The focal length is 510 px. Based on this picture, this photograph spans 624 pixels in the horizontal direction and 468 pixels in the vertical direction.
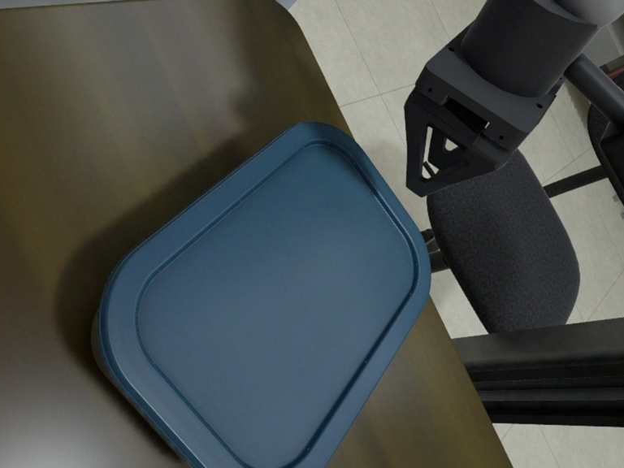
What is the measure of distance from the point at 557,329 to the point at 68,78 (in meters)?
0.702

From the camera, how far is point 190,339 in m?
0.275

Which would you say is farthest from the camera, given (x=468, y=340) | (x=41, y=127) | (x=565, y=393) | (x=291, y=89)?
(x=468, y=340)

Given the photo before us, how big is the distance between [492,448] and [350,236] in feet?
0.945

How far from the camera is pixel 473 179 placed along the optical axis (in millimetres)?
1076

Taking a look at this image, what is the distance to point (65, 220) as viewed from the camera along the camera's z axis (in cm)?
31.4

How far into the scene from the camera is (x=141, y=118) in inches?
14.37

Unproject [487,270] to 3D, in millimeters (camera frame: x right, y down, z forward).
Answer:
(348, 73, 1019)

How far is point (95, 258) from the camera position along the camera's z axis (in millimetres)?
319

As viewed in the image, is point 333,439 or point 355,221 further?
point 355,221

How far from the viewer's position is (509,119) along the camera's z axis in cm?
26.4

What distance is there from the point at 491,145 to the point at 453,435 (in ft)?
0.980

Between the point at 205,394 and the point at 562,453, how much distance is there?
1982mm

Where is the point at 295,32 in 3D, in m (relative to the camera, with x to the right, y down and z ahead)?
(-0.016, -0.195, 0.489)

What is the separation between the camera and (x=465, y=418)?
490mm

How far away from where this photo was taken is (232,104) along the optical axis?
42.0 cm

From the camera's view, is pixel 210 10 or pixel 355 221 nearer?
pixel 355 221
